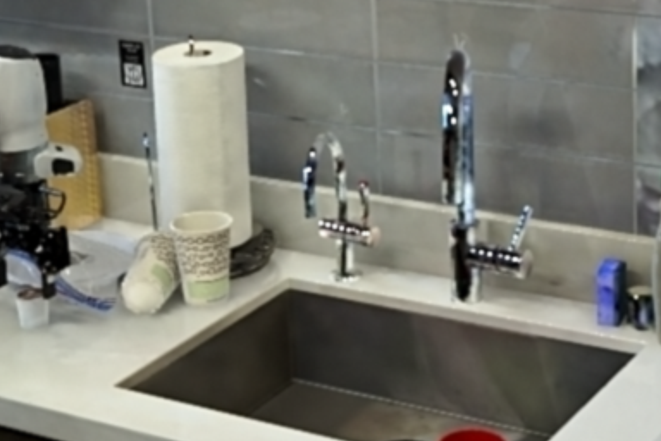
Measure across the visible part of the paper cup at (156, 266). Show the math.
Actual size ~ 13.2 cm
Edge pixels: (141, 314), (168, 231)
Size in the image = sqrt((168 - 141)**2 + (314 - 231)**2) = 87 px
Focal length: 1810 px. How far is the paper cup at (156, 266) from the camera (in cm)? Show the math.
Depth = focal length * actual size / size in the image = 1810 * 13.2 / 87 = 274.6 cm
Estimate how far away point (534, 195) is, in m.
2.543
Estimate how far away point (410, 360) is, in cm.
258.9
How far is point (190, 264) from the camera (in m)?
2.552
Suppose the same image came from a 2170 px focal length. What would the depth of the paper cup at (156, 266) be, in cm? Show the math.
Depth = focal length * actual size / size in the image = 2170 * 13.2 / 87 = 329.2 cm
